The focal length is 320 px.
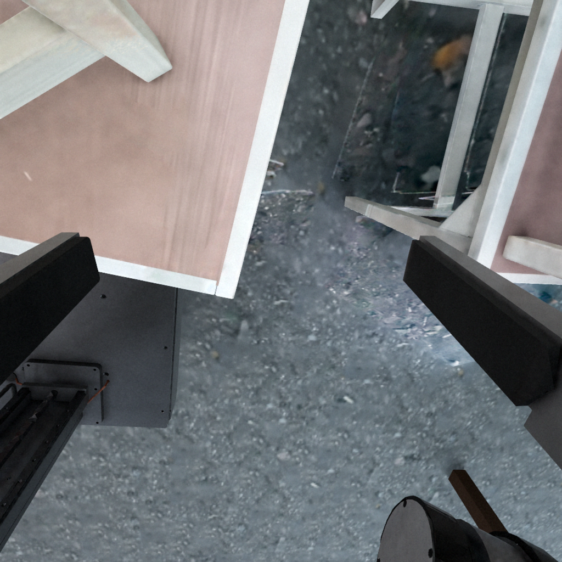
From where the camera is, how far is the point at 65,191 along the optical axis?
0.34 meters

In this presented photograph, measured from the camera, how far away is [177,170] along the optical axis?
344mm

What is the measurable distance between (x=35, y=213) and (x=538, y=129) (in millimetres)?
573

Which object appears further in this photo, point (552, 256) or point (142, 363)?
point (142, 363)

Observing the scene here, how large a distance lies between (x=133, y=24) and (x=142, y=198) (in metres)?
0.17

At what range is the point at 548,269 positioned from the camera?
35.5 centimetres

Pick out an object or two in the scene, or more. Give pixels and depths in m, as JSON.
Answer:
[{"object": "white wooden stool", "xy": [525, 246], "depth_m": 0.385}]

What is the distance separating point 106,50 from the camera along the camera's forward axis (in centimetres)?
21.2

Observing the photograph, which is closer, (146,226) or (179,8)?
(179,8)

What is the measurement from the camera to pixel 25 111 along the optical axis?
31.0cm

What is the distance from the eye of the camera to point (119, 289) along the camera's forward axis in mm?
728

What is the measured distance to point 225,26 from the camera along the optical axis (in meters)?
0.30

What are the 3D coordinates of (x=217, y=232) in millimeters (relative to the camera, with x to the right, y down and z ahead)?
(-76, -57, 374)

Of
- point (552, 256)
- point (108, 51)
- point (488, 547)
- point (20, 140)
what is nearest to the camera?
point (488, 547)

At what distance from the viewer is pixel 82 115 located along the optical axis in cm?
31.6

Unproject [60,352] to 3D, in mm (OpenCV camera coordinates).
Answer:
(-538, 174, 771)

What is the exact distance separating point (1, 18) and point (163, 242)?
0.777 feet

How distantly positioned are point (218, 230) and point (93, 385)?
0.67m
